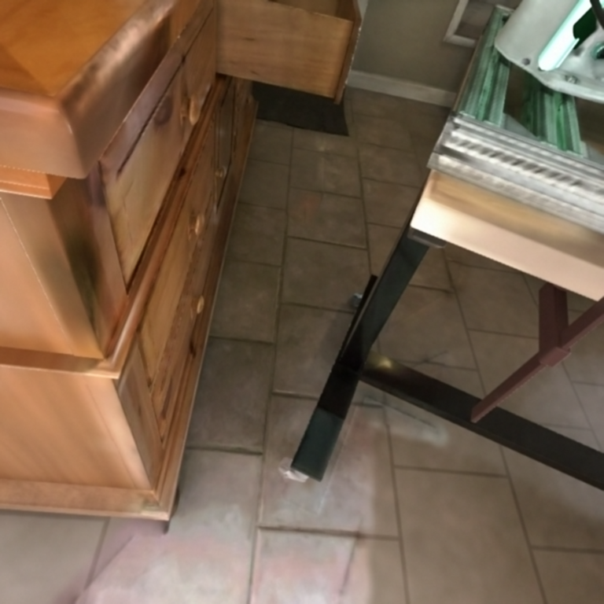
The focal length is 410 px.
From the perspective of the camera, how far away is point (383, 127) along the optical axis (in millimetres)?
2138

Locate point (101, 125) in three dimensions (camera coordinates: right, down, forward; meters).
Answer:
(-0.096, -0.085, 0.195)

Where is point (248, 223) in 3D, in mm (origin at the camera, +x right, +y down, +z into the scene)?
(-191, -282, 1460)

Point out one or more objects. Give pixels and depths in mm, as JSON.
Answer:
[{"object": "wooden furniture", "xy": [164, 381], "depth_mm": 696}]

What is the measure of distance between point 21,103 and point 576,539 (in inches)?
50.19

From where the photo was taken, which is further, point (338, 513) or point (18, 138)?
point (338, 513)

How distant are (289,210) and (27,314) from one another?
1.27 metres

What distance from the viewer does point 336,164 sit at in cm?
181.8

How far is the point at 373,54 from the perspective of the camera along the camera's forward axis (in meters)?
2.27

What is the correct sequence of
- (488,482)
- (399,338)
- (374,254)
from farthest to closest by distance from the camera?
1. (374,254)
2. (399,338)
3. (488,482)

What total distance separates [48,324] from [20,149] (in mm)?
224

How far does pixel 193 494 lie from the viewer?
872 mm

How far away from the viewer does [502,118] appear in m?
0.36

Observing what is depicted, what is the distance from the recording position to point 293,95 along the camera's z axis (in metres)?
2.17

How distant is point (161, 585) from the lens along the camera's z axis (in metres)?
0.76

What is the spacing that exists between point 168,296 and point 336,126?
1.71 m

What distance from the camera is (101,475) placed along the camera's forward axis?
2.259ft

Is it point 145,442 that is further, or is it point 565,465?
point 565,465
